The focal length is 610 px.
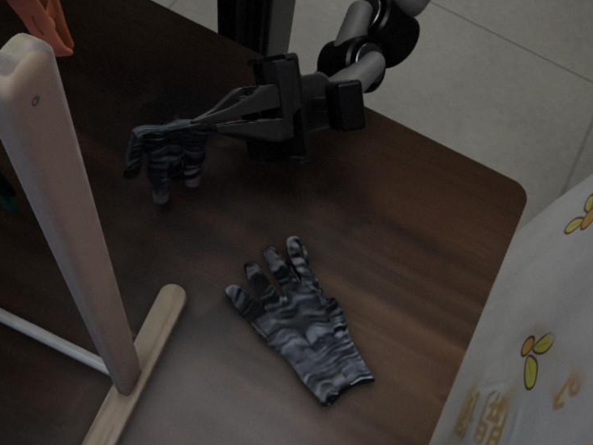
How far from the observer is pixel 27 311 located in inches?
25.07

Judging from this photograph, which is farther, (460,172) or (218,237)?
(460,172)

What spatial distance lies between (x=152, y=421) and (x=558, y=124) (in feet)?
4.900

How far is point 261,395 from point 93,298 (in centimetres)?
30.1

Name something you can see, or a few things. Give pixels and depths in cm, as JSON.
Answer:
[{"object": "gray striped glove", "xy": [163, 147], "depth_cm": 59.6}, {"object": "wooden drying rack", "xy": [39, 111], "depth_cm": 22.7}]

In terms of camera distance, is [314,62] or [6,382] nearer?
[6,382]

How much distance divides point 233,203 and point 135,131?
19.5 cm

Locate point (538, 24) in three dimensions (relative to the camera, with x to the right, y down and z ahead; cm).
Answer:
(73.1, -59.8, 185.8)

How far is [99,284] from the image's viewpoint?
0.375m

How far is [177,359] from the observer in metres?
0.635

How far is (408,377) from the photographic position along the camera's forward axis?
25.82 inches

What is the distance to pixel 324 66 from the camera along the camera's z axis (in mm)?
635

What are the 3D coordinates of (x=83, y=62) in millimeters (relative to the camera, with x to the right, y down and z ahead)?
(-269, -202, 763)

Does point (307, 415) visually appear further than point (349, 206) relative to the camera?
No

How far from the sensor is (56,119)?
0.241 metres

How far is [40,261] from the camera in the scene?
65.9 cm

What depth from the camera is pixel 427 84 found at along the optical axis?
1727mm

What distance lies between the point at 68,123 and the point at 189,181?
404mm
